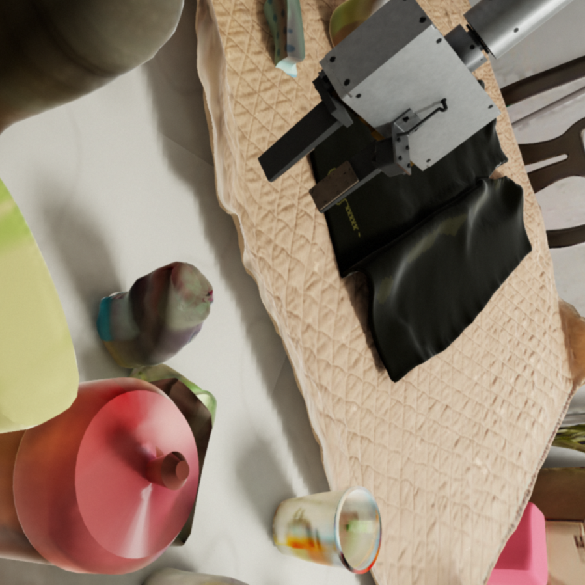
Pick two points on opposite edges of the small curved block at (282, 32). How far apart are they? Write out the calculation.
Physical size ~ 3.5 cm
Edges: (272, 34), (303, 29)
Size in the image = sqrt((303 - 272)**2 + (34 - 29)**2) = 31 px
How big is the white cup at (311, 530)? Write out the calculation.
Physical size ~ 10.1 cm
Edges: (272, 530), (381, 530)
Size in the image = 381 - 272 = 109 px
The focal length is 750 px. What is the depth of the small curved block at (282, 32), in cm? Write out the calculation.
Distance = focal length * physical size / size in the image = 750 * 3.5 / 31 = 84.7 cm
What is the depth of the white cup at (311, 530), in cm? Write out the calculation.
Distance = focal length * physical size / size in the image = 750 * 10.1 / 109 = 69.5 cm
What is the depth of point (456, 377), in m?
1.046
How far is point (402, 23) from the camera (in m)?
0.533
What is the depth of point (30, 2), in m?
0.375
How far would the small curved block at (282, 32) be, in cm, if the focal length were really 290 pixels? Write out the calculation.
Distance = focal length * physical size / size in the image = 290 * 3.5 / 31 = 32.7 cm
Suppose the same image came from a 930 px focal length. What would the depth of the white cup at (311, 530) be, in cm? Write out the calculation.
Distance = focal length * physical size / size in the image = 930 * 10.1 / 109 = 86.2 cm
